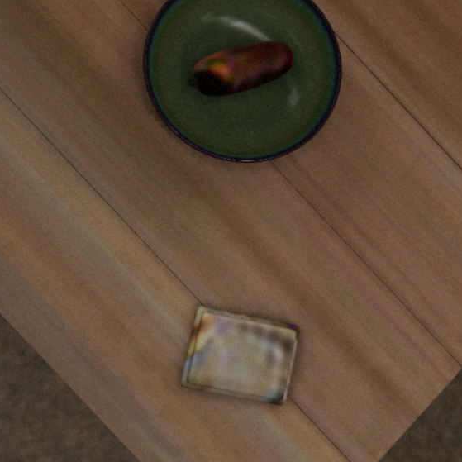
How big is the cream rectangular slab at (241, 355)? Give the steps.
Physical span ≈ 10.8 cm
Edges: (188, 345), (293, 366)
Apparent span = √((293 - 188)² + (366 - 345)²) = 107 px
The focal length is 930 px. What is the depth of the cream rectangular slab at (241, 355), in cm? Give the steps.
Distance = focal length · physical span / apparent span = 930 · 10.8 / 107 = 93.9 cm
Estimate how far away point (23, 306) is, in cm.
90.5
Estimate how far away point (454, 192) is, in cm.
103.2
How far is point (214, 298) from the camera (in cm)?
94.9
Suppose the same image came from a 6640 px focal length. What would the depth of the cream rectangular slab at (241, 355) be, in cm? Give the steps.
Distance = focal length · physical span / apparent span = 6640 · 10.8 / 107 = 670.2 cm
